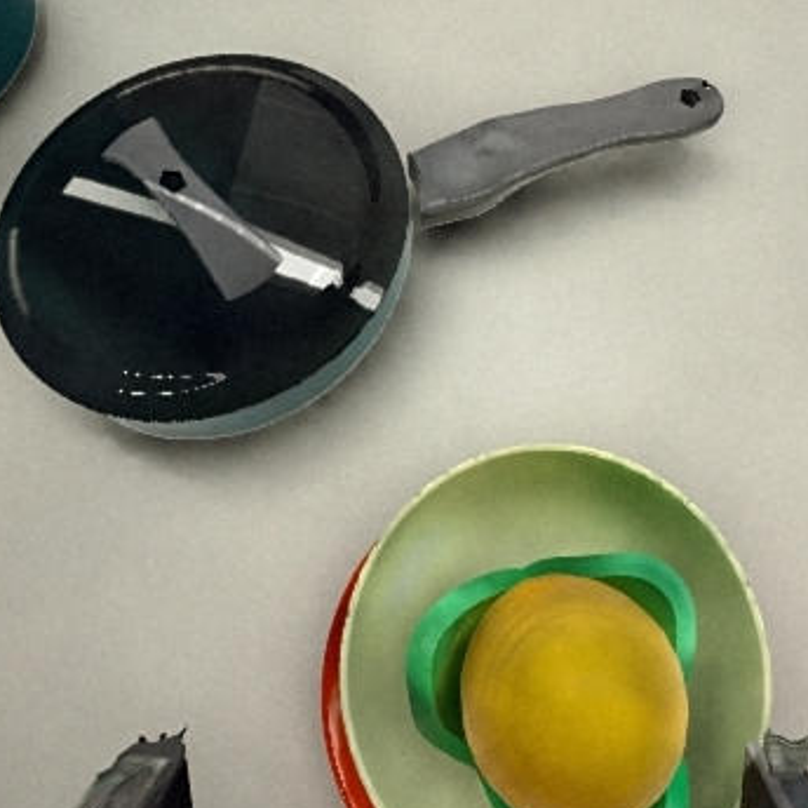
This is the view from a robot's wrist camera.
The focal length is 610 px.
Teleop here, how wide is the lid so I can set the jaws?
Somewhere near 11.3 centimetres.
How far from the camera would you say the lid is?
The camera is 15.9 centimetres from the lid.
